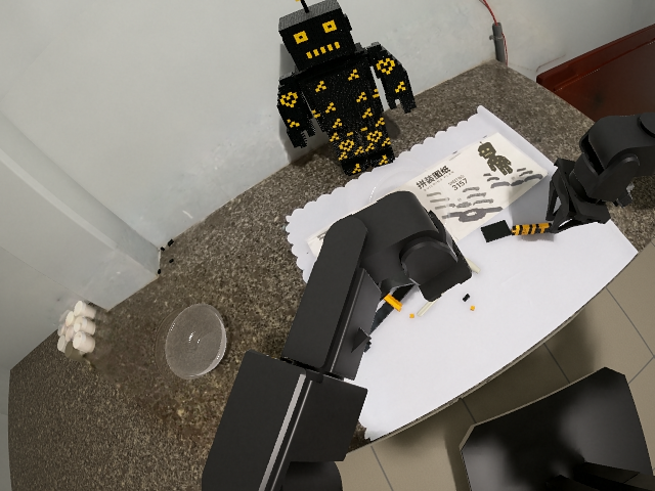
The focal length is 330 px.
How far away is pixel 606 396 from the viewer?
70.1 cm

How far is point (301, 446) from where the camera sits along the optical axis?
0.227 meters

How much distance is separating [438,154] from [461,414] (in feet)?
3.175

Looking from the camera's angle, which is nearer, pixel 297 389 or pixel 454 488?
pixel 297 389

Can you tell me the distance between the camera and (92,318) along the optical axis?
84.4 cm

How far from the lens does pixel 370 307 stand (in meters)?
0.327

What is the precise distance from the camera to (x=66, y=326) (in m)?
0.806

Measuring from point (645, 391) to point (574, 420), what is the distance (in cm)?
51.6

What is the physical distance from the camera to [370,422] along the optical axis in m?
0.464

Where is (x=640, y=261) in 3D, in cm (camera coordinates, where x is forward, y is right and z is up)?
(103.3, 143.7, -7.3)

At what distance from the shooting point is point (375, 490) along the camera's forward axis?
1025mm

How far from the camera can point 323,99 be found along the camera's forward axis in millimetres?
580

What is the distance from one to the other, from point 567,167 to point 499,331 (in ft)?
0.895

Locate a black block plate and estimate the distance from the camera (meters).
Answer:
(497, 229), 0.546 meters

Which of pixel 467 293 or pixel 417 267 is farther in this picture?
pixel 467 293

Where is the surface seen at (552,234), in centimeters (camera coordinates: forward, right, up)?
(50.4, 40.8, 2.0)

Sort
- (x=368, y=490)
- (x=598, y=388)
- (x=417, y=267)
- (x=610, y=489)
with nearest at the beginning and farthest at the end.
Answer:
(x=417, y=267)
(x=610, y=489)
(x=598, y=388)
(x=368, y=490)

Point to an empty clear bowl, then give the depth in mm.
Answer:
(206, 335), 660 mm

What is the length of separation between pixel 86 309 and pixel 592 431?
1.617 m
